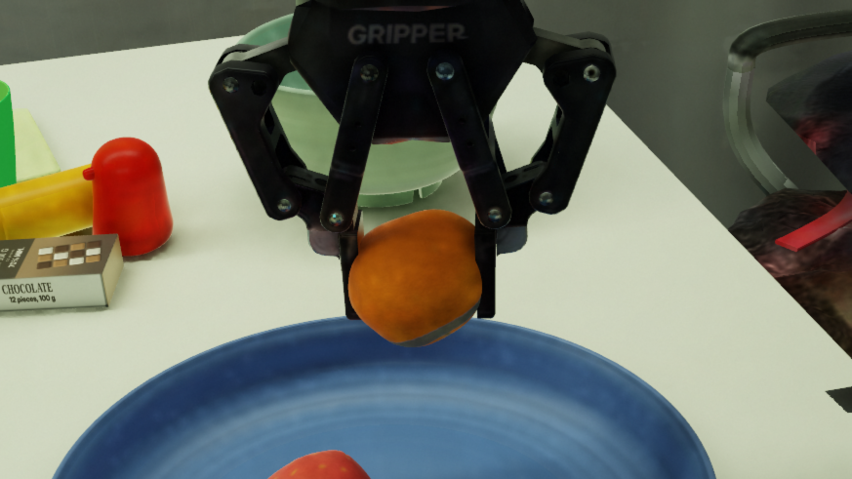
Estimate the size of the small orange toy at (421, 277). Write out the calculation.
Actual span ≈ 4.8 cm
Endpoints: (348, 287), (479, 271)
Span in the image = √((479 - 348)² + (287 - 271)²) = 132 px
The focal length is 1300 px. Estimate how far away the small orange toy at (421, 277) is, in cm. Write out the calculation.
Distance from the camera = focal length · actual span / span in the image = 1300 · 4.8 / 132 = 47.3 cm
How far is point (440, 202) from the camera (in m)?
0.770
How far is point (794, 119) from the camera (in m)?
1.144
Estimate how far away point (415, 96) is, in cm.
44.0
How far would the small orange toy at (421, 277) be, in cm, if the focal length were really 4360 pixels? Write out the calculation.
Distance from the camera = focal length · actual span / span in the image = 4360 · 4.8 / 132 = 158.5 cm
